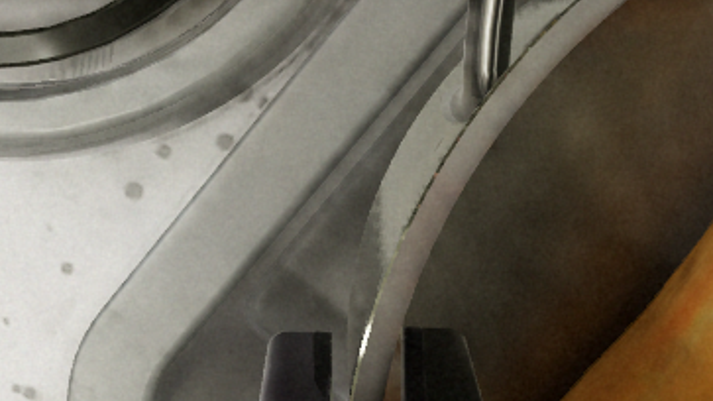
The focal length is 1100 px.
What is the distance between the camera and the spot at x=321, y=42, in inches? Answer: It's roughly 7.1 in from the lens.
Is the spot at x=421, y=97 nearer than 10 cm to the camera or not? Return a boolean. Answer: false
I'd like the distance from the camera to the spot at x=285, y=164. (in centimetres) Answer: Roughly 18.3 cm.
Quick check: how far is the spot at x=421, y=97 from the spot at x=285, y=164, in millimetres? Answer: About 73 mm apart.
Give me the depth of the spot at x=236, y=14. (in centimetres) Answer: Maybe 17.0 cm.
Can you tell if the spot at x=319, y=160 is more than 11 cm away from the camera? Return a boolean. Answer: true
